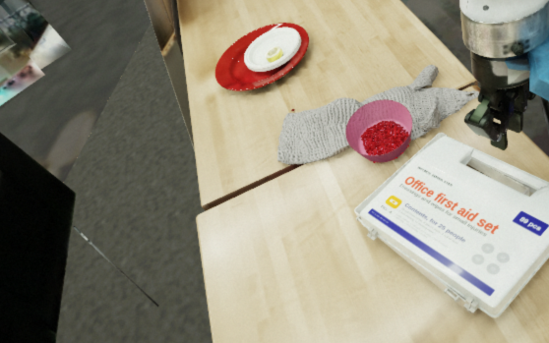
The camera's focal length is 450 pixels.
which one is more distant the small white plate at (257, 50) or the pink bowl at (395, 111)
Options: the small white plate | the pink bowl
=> the small white plate
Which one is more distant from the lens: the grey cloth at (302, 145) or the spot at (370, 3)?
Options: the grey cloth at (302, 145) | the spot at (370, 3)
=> the spot at (370, 3)
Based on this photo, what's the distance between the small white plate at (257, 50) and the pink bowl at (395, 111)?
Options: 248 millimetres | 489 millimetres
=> 489 millimetres
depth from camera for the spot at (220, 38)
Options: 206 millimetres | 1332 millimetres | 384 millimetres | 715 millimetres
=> 1332 millimetres
